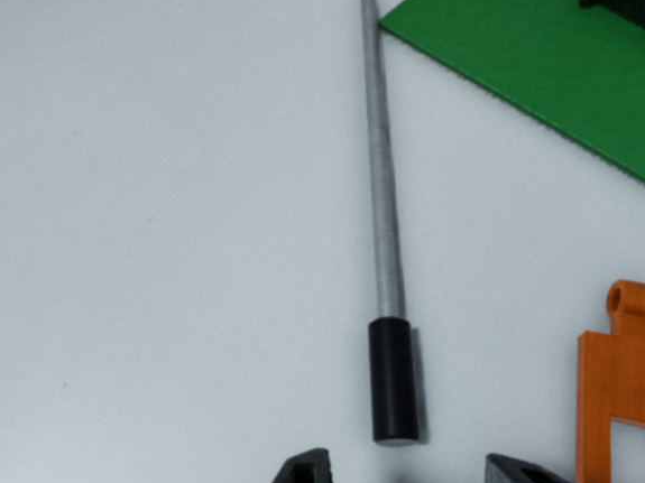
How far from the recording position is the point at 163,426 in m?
0.147

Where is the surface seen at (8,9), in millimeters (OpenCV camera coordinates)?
(-131, -97, 231)

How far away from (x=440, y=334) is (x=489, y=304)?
0.018 m

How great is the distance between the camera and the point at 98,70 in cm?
21.3

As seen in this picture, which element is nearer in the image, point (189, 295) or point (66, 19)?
point (189, 295)

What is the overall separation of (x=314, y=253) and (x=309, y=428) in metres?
0.053

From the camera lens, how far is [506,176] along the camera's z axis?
18.7cm

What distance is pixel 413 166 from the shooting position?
189 millimetres

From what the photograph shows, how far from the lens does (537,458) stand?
0.143 meters

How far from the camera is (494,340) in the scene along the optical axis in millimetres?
158

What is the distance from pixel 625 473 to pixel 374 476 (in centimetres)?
6.4

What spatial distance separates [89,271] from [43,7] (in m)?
0.131

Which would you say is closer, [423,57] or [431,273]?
[431,273]

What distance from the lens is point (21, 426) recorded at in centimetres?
14.8

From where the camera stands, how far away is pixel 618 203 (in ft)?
0.594

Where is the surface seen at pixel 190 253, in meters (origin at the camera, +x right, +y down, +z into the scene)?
(-0.041, 0.004, 0.173)

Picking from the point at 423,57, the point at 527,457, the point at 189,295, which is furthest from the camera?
the point at 423,57

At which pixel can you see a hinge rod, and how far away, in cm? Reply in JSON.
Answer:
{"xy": [399, 379], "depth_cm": 14.0}
